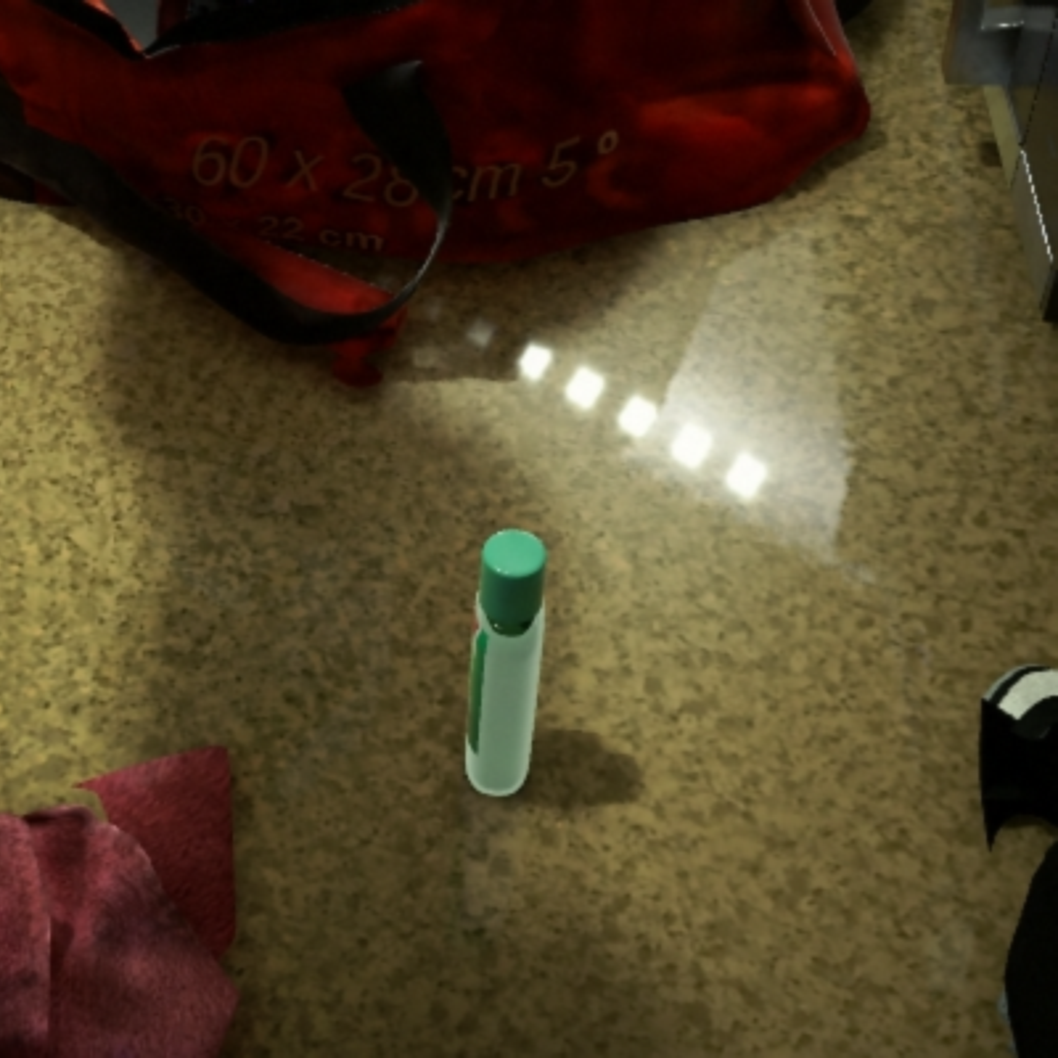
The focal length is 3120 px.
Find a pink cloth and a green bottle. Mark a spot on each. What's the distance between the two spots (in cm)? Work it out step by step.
Pink cloth: pixel (138, 868), depth: about 109.2 cm
Green bottle: pixel (509, 739), depth: about 112.0 cm
Offset in the image plane: about 13.9 cm
Depth offset = 112.0 - 109.2 = 2.8 cm
Straight-line distance = sqrt(offset in the image plane^2 + depth offset^2) = sqrt(13.9^2 + 2.8^2) = 14.2 cm
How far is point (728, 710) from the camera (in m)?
1.175
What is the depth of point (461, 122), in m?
1.264
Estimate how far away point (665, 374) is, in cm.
129.4
